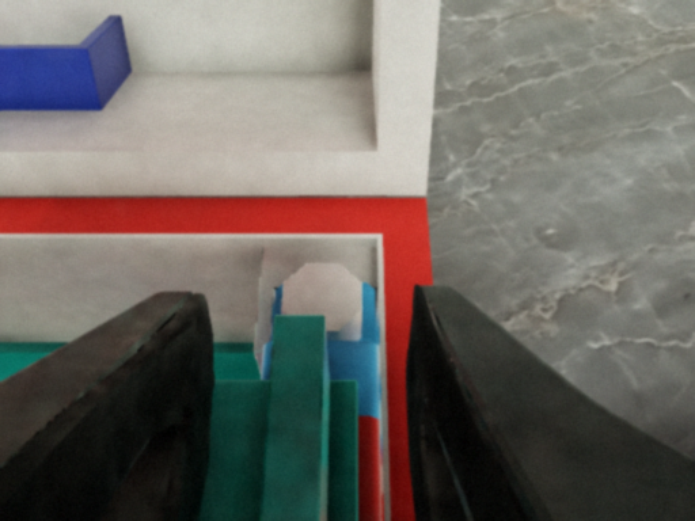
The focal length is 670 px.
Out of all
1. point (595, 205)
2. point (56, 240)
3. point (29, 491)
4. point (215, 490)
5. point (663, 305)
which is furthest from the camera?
point (595, 205)

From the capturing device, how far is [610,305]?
208 mm

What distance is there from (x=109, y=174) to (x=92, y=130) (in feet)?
0.039

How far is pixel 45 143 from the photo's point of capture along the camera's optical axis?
131mm

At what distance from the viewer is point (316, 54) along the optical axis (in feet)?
0.528

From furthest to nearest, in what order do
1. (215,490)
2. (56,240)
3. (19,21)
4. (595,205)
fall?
(595,205), (19,21), (56,240), (215,490)

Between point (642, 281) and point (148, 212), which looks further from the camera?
point (642, 281)

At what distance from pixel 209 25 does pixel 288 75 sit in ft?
0.071

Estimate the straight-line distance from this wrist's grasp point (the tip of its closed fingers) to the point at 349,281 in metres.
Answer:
0.030

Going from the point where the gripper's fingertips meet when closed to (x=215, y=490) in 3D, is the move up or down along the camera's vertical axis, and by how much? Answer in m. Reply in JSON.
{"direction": "down", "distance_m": 0.021}

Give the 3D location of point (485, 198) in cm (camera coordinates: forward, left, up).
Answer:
(23.0, -4.8, 2.1)

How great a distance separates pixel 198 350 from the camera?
0.075 metres

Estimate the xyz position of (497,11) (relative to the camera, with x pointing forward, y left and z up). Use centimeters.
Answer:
(28.3, -6.4, 10.6)

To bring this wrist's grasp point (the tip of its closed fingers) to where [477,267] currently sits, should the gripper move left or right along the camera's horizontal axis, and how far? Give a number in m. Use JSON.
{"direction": "right", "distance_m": 0.046}

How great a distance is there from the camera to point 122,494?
6.8 centimetres

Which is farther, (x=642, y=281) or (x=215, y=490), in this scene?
(x=642, y=281)

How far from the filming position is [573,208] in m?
0.228

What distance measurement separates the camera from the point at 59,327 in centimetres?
16.1

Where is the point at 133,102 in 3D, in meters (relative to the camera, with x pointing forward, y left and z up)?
(0.148, 0.047, 0.035)

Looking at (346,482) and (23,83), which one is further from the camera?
(23,83)

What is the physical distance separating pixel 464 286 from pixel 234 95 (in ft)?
0.324

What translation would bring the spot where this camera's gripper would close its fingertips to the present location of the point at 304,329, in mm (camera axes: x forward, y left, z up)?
(-3, 1, 1)

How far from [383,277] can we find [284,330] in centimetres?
4.8

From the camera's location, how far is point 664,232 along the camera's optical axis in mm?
222

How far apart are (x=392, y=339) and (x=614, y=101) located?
0.183 m

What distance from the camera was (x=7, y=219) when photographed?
0.131 m

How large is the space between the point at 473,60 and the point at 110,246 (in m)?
0.184
